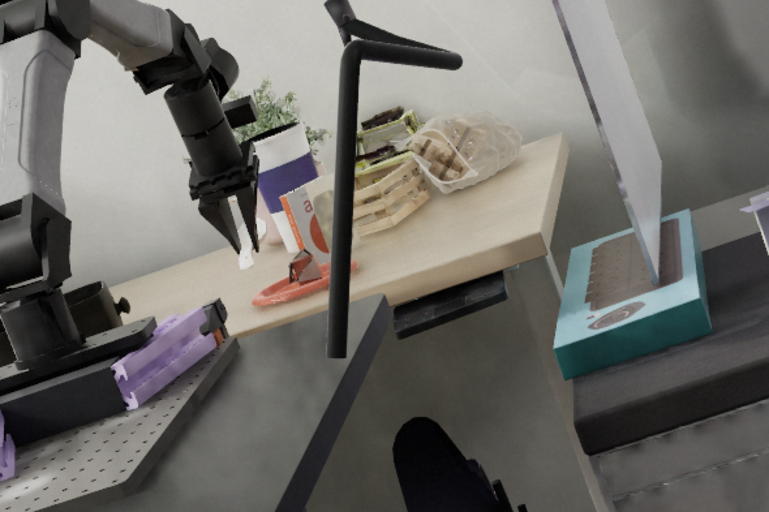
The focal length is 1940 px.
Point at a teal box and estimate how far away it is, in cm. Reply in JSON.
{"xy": [598, 314], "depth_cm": 207.5}
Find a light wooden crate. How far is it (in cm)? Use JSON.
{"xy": [378, 214], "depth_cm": 252.1}
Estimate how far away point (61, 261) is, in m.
1.823
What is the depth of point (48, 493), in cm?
156.3
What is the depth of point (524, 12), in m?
2.843
